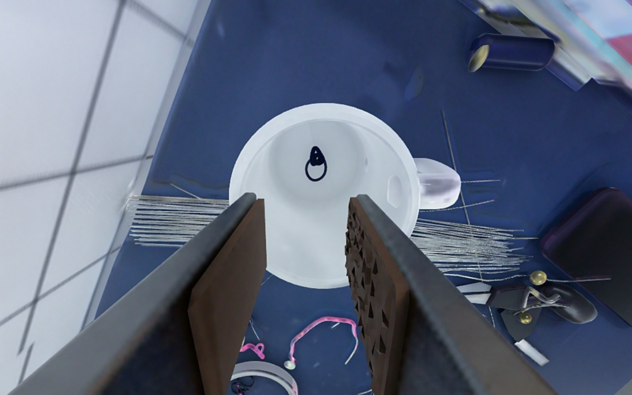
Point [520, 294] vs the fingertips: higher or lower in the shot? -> lower
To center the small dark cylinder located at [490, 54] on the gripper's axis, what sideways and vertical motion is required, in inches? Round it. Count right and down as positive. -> [5, -3]
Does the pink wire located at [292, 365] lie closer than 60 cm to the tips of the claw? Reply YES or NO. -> YES
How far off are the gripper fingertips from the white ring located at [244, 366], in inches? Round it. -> 10
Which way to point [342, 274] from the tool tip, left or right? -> right
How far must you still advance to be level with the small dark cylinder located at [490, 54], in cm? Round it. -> 12
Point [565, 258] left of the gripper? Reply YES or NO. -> NO
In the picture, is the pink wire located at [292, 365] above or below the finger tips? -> below
